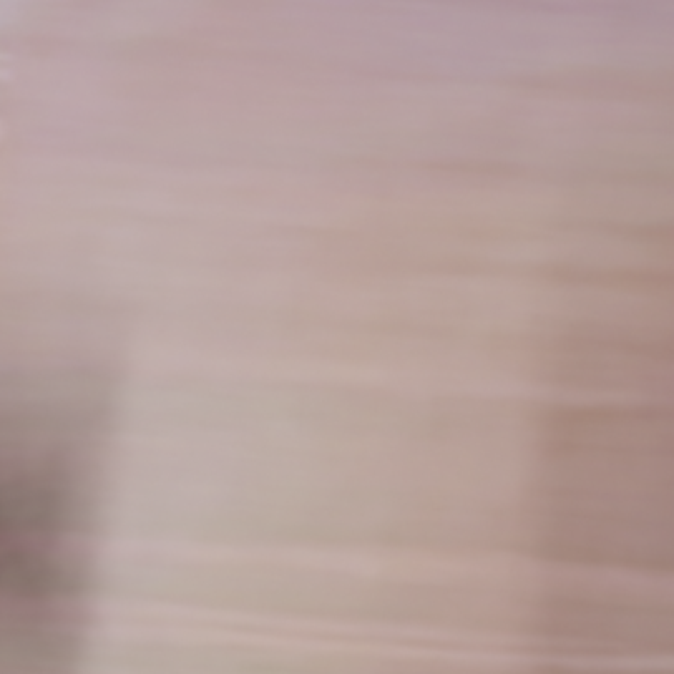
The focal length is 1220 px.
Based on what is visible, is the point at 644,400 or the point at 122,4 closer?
the point at 644,400

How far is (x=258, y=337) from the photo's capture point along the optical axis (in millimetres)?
385

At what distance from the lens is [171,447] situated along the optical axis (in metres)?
0.381

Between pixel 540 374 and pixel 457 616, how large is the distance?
3.11 inches

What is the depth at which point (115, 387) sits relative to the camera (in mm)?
384

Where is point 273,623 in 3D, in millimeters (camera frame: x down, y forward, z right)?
(88, 371, -20)

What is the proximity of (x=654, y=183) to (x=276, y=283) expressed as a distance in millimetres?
125

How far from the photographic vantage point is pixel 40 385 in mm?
385

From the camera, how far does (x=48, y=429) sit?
38.3 centimetres

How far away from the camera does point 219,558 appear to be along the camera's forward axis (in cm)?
37.5

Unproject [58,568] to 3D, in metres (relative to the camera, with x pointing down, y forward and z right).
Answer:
(0.072, 0.376, -0.086)

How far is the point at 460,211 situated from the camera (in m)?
0.389

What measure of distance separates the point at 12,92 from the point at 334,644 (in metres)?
0.205

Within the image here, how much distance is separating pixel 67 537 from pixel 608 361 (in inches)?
6.97

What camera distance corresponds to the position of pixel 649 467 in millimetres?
374

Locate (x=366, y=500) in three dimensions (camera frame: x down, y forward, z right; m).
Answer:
(0.051, 0.376, 0.009)

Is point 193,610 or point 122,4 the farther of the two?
point 122,4

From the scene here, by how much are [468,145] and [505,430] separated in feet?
0.303

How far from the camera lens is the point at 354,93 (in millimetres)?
396

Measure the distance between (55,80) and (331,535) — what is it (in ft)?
0.566
